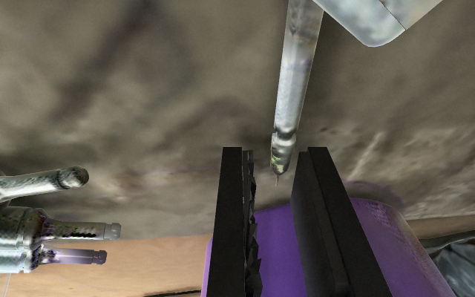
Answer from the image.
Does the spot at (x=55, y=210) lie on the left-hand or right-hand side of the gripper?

left

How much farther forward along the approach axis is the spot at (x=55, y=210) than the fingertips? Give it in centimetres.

roughly 0.8 centimetres

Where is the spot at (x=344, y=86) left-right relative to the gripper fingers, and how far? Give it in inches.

right: 0.8 inches

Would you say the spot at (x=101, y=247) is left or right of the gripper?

left

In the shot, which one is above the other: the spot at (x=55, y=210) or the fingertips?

the fingertips

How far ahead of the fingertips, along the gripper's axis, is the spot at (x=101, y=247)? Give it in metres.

roughly 0.022 metres

